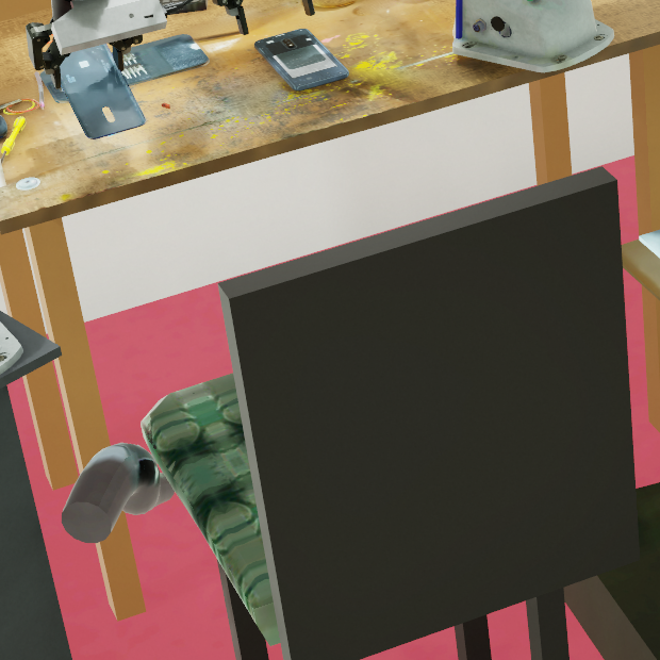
The picture puts the phone back cover @ (83,91) at a depth of 2.8 m.
Taking depth into account, the point at (4,488) and the phone back cover @ (83,91) are 0.5 m apart.
The camera sees the point at (118,124) at a depth of 2.8 m.
